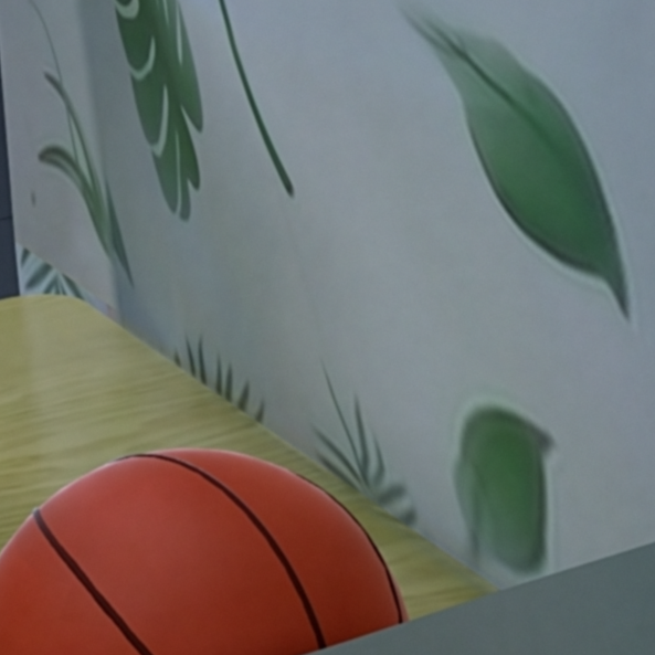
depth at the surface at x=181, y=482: 1000 mm
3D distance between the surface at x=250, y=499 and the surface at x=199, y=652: 51 mm
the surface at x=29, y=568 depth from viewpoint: 996 mm
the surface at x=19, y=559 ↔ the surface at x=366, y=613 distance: 100 mm
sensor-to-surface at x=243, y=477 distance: 1006 mm
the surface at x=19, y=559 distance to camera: 1003 mm
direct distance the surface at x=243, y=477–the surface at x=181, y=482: 18 mm
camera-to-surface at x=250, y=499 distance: 997 mm
